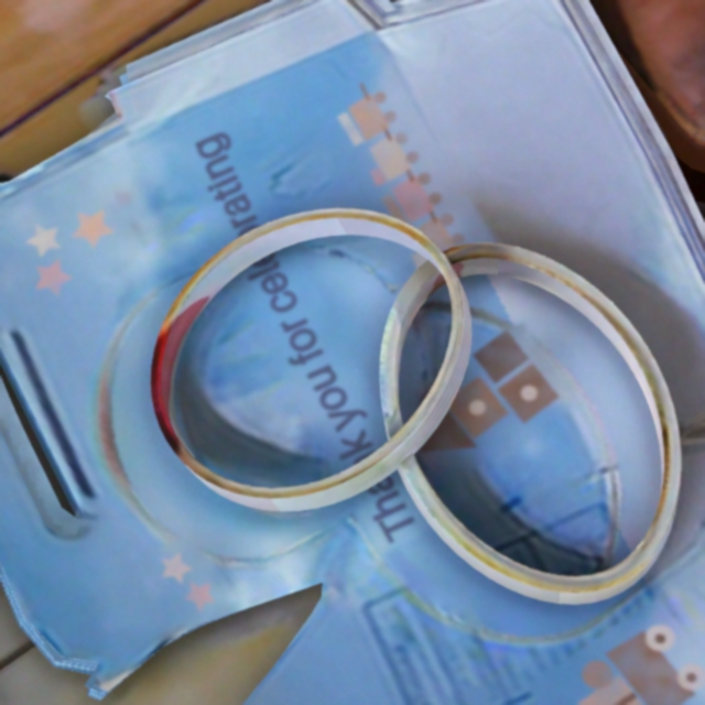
What's the grasp width for the round white ring at pixel <162, 373>?
=> 8.8 centimeters
Work out how far the light blue printed card at pixel <50, 500> is from the camera's viewpoint.
=> 69.9 centimeters
